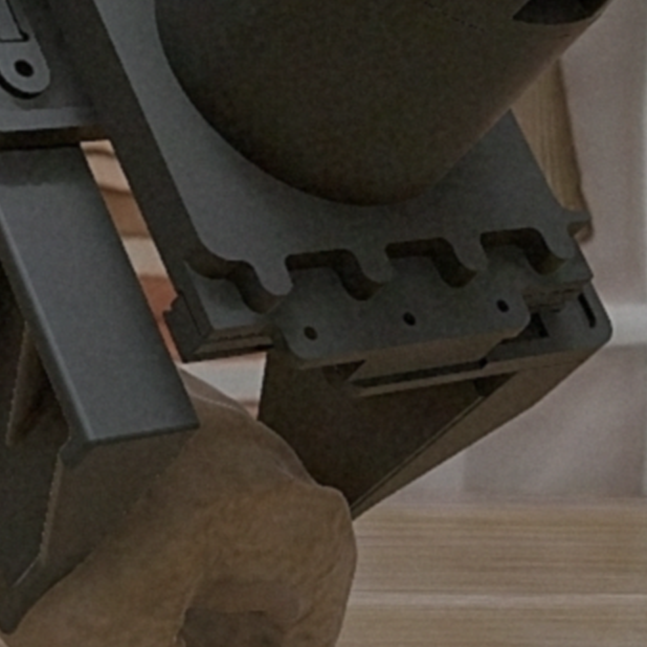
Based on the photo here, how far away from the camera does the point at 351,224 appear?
39.8 cm

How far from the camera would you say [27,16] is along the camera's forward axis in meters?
0.41

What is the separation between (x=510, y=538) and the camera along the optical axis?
3.337 ft

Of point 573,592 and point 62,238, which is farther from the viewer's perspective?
point 573,592

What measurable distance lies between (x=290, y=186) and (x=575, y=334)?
68mm

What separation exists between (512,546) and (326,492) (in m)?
0.56

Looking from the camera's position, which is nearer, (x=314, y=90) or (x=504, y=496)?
(x=314, y=90)

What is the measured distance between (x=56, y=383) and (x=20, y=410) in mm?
36

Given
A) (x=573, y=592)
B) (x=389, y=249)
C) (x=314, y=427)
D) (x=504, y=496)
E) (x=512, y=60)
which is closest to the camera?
(x=512, y=60)

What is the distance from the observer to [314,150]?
38.8 cm

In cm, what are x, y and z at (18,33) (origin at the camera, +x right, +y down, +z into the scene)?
(-4.8, -4.6, 40.6)

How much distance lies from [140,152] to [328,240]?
32 millimetres

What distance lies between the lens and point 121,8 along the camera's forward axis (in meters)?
0.40

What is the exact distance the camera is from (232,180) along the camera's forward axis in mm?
389

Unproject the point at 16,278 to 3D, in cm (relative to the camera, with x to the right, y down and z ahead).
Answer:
(-4.7, -0.7, 39.1)

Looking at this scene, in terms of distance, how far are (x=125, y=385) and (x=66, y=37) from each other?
0.185 feet

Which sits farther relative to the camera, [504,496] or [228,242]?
[504,496]

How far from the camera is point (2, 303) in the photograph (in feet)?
1.41

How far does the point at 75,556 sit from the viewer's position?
424 mm

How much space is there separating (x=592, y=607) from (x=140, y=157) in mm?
552

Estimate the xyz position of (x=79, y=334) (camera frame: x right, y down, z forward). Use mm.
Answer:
(-37, 2, 390)

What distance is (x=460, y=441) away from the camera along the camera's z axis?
45.6 centimetres

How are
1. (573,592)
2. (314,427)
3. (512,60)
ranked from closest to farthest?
(512,60) → (314,427) → (573,592)
